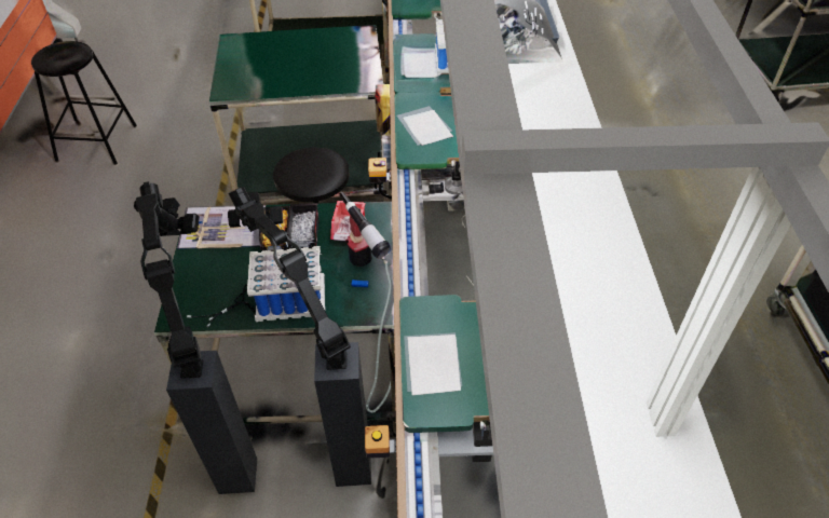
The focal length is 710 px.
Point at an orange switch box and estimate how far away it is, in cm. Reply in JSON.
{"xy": [382, 442], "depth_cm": 206.0}
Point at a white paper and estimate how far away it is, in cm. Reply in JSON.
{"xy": [425, 67], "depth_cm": 332.7}
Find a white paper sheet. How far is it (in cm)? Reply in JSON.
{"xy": [422, 353], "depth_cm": 224.6}
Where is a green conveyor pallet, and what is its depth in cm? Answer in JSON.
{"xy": [429, 413], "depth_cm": 210.4}
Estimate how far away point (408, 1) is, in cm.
374.8
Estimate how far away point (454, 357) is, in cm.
223.4
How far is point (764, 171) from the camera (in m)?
1.003
